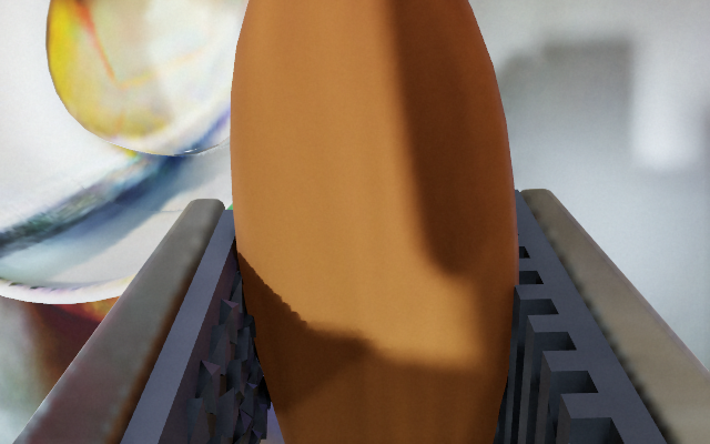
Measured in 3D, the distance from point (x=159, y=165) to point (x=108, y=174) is 1.7 cm.
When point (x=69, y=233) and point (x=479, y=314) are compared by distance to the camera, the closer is point (x=479, y=314).
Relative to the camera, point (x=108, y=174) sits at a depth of 23.3 cm.
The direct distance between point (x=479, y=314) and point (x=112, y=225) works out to 18.8 cm.
